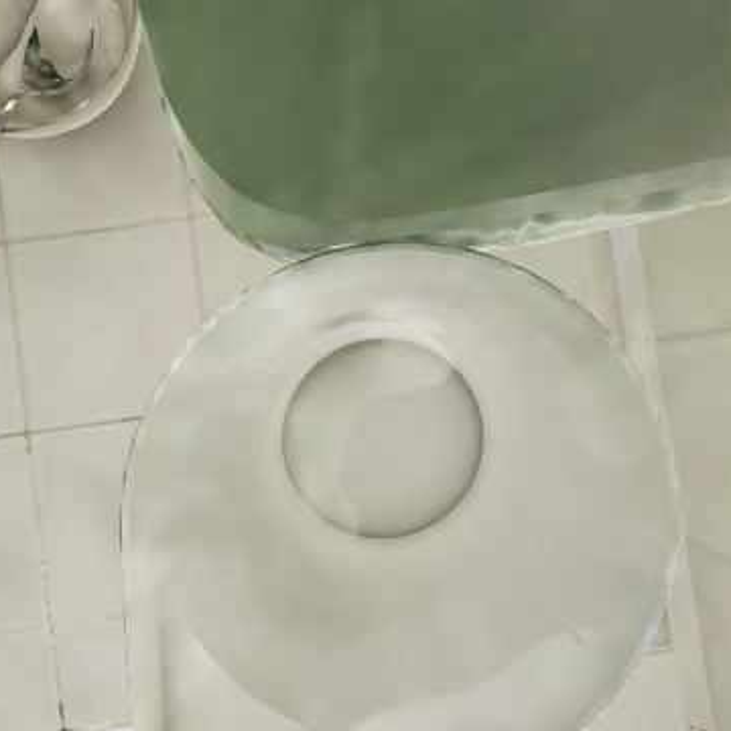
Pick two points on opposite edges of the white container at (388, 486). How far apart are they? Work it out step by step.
True size ≈ 13.8 cm
Opposite edges: (121, 486), (677, 486)
Size in pixels = 677 - 121 = 556 px
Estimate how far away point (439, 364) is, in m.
0.348
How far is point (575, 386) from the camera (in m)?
0.186
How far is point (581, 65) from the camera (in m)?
0.124
